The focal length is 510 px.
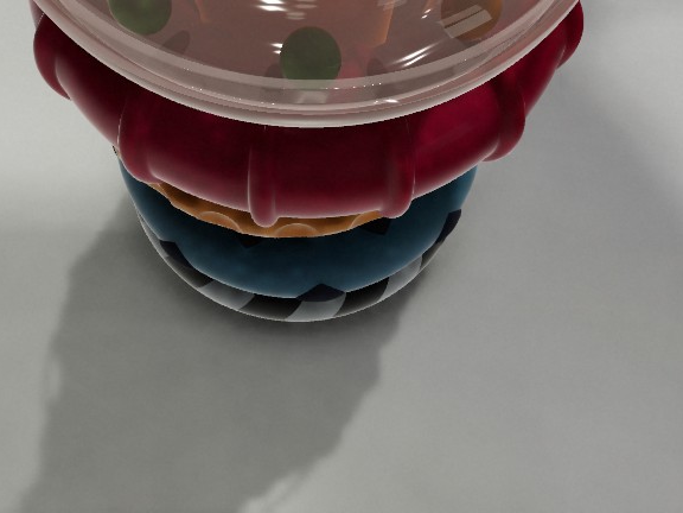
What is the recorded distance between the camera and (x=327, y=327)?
0.163m

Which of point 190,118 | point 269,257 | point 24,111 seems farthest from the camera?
point 24,111

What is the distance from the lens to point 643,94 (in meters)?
0.193

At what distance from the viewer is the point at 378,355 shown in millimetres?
162

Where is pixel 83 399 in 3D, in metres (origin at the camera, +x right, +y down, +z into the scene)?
(-0.078, 0.043, 0.152)

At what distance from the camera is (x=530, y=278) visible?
17.2 centimetres

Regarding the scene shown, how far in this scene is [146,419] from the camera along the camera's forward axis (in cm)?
15.2

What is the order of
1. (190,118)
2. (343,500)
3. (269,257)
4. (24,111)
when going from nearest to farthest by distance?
(190,118), (269,257), (343,500), (24,111)

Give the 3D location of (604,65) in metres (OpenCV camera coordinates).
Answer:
(0.098, -0.071, 0.195)

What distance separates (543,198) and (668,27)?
0.091 metres

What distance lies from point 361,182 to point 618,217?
0.141 meters

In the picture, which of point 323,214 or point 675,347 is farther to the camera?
point 675,347

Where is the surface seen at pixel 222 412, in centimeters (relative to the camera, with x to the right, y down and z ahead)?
(-3.6, 4.7, 15.4)

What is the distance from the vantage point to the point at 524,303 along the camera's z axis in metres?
0.170

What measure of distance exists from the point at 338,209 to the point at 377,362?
93mm

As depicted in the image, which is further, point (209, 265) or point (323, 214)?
point (209, 265)

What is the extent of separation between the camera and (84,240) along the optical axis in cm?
16.5

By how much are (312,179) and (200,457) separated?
0.112 m

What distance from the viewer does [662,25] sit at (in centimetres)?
20.2

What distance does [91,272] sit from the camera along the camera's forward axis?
162 mm

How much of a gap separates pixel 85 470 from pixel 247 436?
47 millimetres

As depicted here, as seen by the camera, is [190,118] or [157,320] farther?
[157,320]
